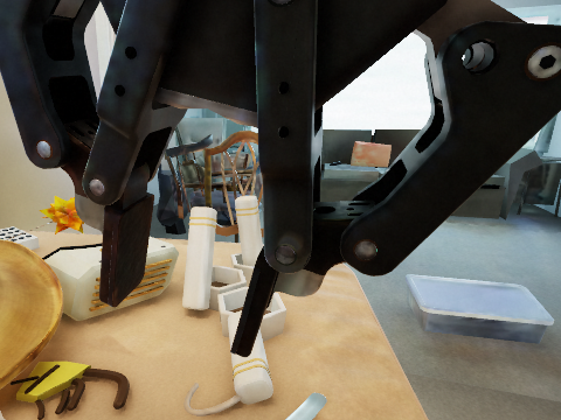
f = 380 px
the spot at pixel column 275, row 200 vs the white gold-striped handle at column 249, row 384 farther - The white gold-striped handle at column 249, row 384
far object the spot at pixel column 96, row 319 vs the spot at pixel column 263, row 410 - The spot at pixel column 96, row 319
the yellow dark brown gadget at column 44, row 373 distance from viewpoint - 31 cm
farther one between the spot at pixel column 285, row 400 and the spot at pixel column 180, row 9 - The spot at pixel column 285, row 400
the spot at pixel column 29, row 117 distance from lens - 10 cm
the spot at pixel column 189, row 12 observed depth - 8 cm
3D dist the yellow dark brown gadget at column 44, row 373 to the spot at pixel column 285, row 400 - 23 cm
